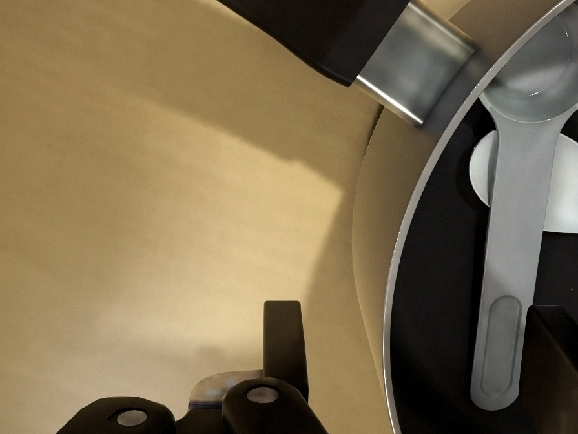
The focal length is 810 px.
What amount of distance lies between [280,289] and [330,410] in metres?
0.051

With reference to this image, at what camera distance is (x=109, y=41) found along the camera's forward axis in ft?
0.860

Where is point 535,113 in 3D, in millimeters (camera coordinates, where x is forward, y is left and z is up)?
(257, -79, 33)

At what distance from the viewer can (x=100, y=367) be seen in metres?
0.294

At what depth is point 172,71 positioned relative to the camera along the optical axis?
0.265 meters

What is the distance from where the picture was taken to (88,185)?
27.5 centimetres

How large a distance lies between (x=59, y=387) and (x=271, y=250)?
0.092 meters

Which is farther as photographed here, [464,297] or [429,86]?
[464,297]

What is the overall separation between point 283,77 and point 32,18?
8.2cm

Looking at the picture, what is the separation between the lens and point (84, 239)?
0.281m

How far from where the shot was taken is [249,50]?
0.263 m

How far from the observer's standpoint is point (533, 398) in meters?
0.159

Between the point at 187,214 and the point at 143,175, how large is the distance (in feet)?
0.065

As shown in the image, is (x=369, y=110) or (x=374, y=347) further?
(x=369, y=110)

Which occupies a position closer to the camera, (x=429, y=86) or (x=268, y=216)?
(x=429, y=86)

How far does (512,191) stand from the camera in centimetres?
26.2

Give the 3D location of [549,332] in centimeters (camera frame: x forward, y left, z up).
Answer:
(15.1, -4.9, -2.2)
